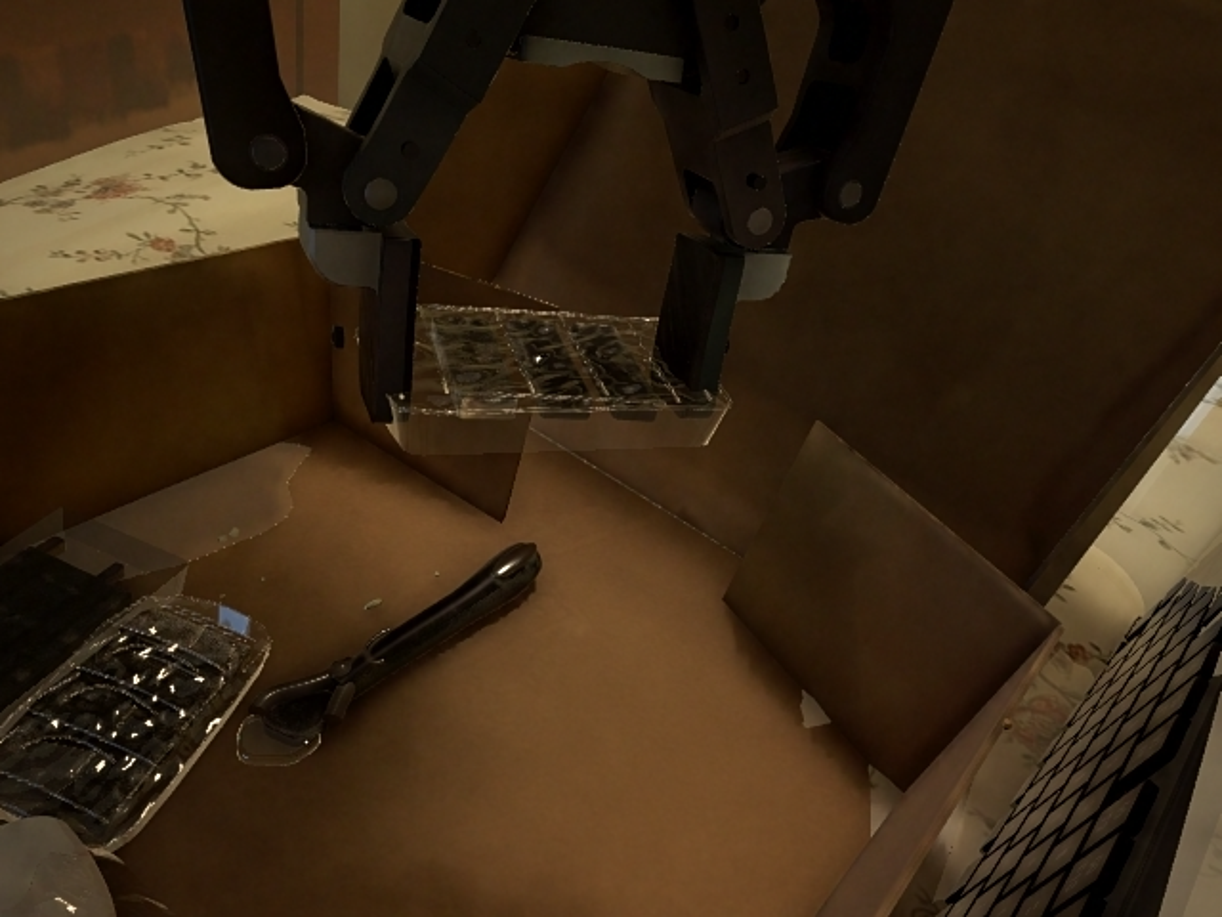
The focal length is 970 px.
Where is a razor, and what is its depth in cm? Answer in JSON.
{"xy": [308, 707], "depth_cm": 29.4}
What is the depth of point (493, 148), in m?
0.414
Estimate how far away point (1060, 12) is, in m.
0.357
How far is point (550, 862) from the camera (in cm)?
27.4
